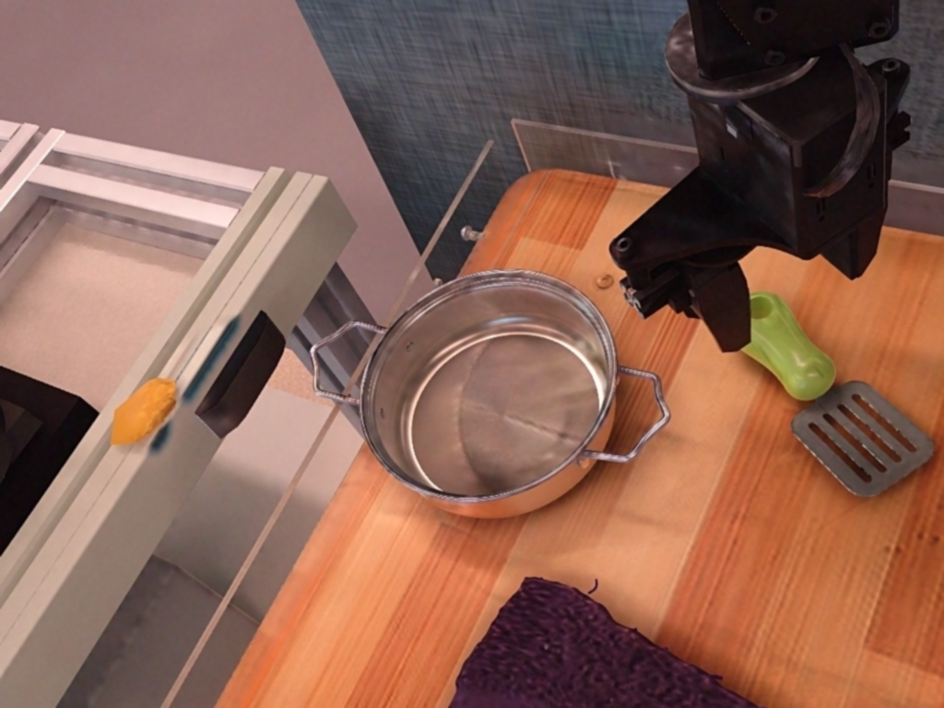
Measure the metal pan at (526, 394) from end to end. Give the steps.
Actual size ≈ 9.8 cm
Endpoints: (371, 451), (611, 330)
Size in the image = √((611 − 371)² + (451 − 330)²) = 269 px
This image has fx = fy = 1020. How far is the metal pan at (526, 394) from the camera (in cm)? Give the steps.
Depth = focal length × actual size ÷ size in the image = 1020 × 9.8 ÷ 269 = 37.2 cm
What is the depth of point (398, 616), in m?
0.36
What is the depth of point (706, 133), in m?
0.28
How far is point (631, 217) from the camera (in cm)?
43.2
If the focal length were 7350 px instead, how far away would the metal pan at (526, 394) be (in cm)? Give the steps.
Depth = focal length × actual size ÷ size in the image = 7350 × 9.8 ÷ 269 = 267.8 cm
